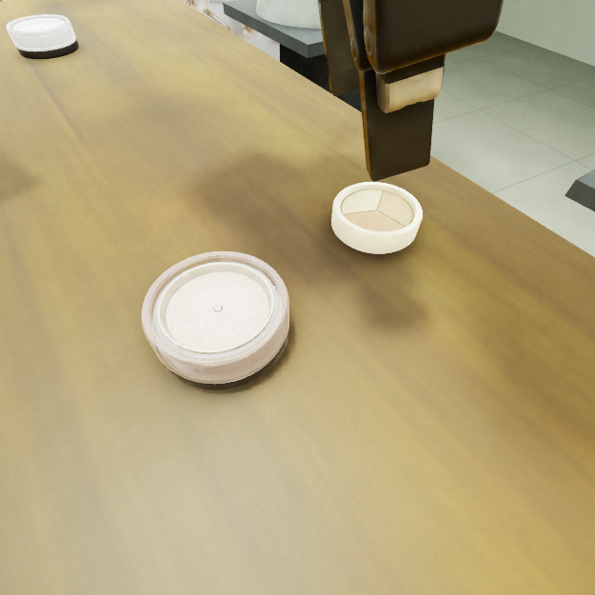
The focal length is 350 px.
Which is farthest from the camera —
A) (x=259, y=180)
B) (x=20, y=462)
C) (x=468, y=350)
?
(x=259, y=180)

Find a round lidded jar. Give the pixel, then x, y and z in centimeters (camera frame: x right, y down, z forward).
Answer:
[231, 334], at (-2.6, 1.5, 13.8)

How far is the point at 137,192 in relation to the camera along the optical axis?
0.228 metres

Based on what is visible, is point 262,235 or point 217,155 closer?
point 262,235

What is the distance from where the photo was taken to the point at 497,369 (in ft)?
0.486

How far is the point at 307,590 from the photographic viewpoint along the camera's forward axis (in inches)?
3.92

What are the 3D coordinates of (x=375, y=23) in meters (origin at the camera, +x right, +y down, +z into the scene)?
(0.017, -0.058, 0.078)

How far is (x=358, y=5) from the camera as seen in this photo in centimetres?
9.5

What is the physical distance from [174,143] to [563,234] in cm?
155.0

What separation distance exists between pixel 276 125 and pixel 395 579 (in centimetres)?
29.3

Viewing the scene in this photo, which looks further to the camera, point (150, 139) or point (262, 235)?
point (150, 139)

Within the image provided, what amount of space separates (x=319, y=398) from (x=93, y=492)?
86 millimetres

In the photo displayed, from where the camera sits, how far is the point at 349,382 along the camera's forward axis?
5.66 inches

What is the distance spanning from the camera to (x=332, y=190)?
231 millimetres

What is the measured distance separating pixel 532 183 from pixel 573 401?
1.786m

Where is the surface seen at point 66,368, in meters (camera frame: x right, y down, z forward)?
(-0.097, 0.030, 0.146)

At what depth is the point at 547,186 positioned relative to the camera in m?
1.561

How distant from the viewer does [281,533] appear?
109 millimetres
